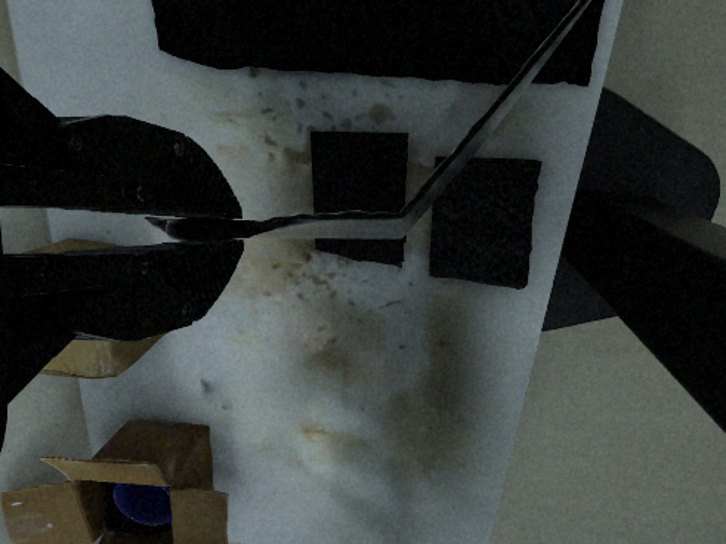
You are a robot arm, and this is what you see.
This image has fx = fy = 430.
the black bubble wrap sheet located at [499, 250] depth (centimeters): 44
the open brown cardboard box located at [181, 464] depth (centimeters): 55
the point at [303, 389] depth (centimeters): 57
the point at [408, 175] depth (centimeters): 46
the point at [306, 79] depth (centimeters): 44
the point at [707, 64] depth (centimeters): 96
